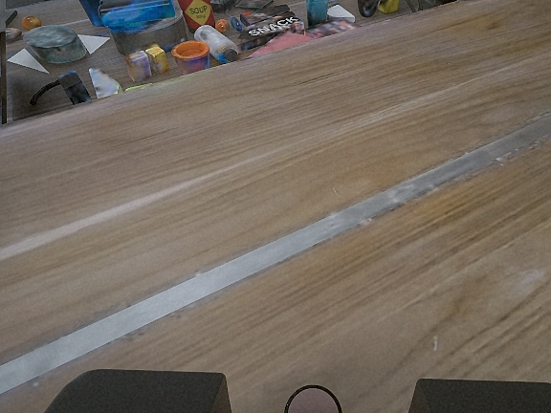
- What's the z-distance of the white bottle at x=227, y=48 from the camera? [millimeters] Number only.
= 667
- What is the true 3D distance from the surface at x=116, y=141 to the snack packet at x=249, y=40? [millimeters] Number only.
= 442
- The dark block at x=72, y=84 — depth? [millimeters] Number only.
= 608
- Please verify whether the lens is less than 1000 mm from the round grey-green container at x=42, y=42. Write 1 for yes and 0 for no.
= 1
